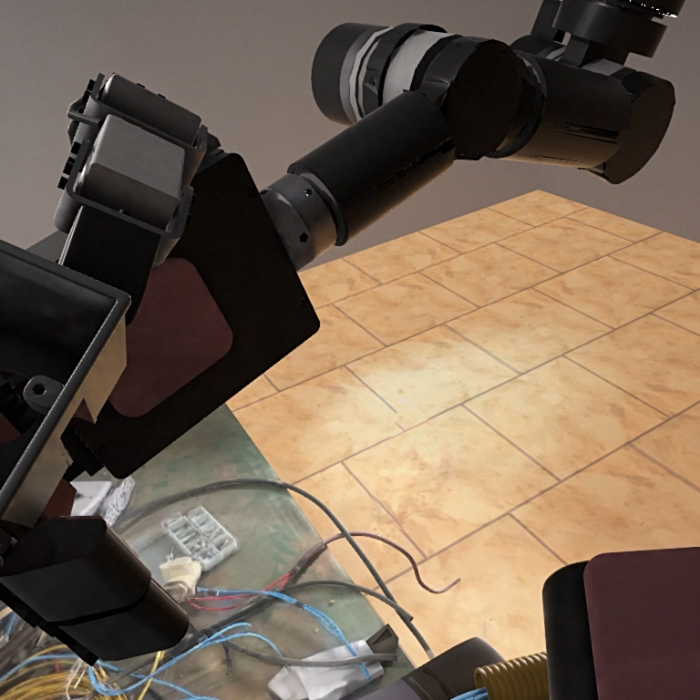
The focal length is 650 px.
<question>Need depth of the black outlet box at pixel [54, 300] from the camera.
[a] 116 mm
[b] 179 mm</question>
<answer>[b]</answer>
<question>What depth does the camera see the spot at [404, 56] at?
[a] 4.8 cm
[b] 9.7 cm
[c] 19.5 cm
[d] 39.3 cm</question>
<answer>[d]</answer>
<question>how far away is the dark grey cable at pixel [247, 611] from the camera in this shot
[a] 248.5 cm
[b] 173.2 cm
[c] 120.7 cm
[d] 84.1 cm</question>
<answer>[d]</answer>
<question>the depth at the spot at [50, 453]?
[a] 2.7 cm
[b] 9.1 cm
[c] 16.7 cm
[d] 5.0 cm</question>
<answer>[c]</answer>
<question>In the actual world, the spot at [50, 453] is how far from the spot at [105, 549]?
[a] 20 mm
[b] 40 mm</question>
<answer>[b]</answer>
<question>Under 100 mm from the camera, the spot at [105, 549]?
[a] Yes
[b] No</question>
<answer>[b]</answer>
